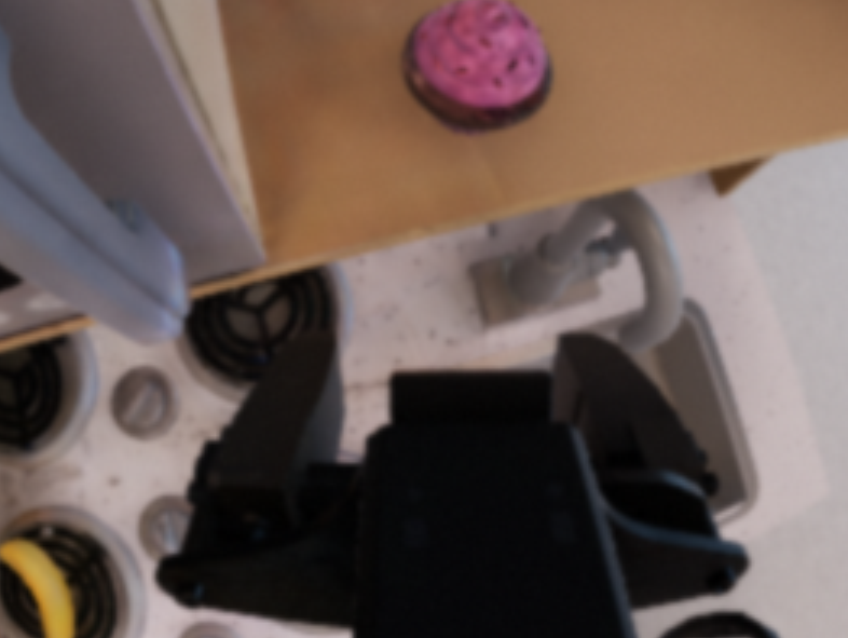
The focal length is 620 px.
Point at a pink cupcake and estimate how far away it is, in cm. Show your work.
Position in the image: (480, 85)
Edges: (411, 94), (540, 39)
Size in pixels = sqrt((540 - 411)^2 + (94 - 39)^2) = 140 px
True size: about 4.5 cm
Distance = focal length * true size / size in pixels = 620 * 4.5 / 140 = 19.9 cm
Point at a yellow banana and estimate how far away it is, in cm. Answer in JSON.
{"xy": [56, 633], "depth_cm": 33.0}
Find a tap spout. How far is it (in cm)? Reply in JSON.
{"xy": [661, 289], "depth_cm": 27.0}
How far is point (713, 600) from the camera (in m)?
0.949
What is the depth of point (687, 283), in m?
0.471
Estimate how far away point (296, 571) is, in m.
0.087
